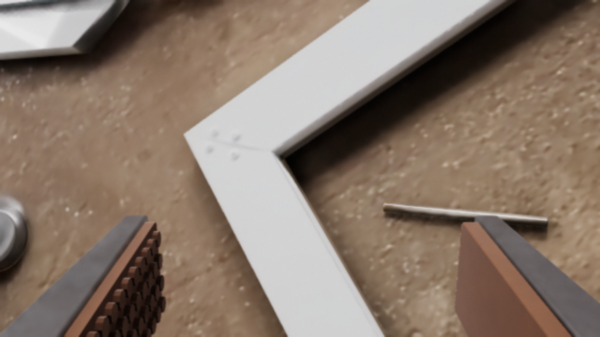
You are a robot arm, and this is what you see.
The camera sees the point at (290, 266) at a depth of 32.6 cm.
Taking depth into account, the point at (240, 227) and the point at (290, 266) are 3.9 cm apart.
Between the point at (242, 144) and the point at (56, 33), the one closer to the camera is the point at (242, 144).
